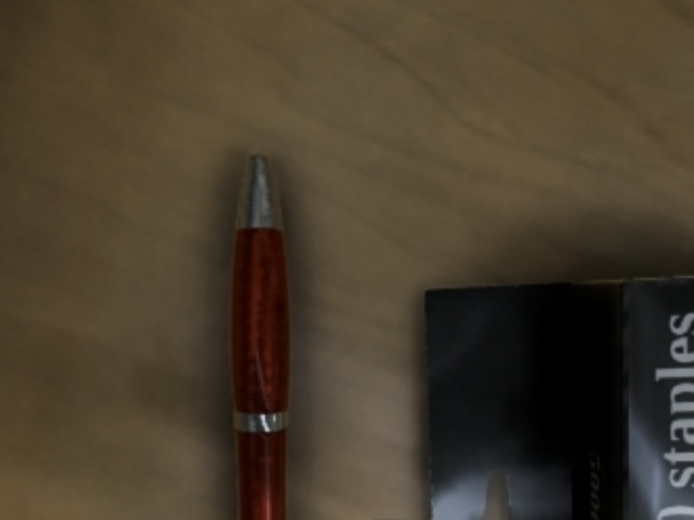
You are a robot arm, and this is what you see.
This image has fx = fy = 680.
<question>If I'm looking through this camera, how far away is the red pen at [257, 394]? Round it.</question>
<answer>0.14 metres</answer>
<question>How far is pixel [474, 352] to pixel [308, 413]? Round it.</question>
<answer>0.04 metres</answer>
<question>What is the direct line distance between pixel [625, 308] and the red pen at [257, 394]? Round it.</question>
<answer>0.07 metres</answer>
